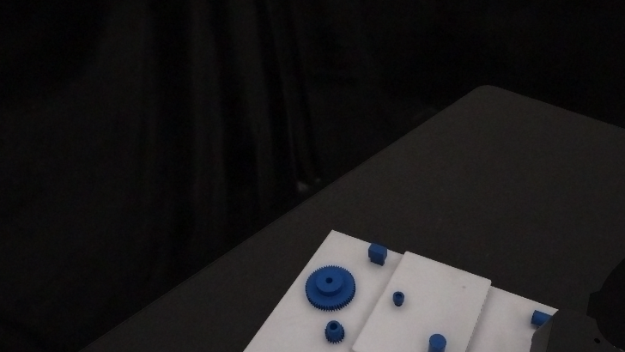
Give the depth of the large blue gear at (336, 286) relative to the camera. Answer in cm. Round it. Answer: 48 cm
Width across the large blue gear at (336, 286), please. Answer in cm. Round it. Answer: 6 cm
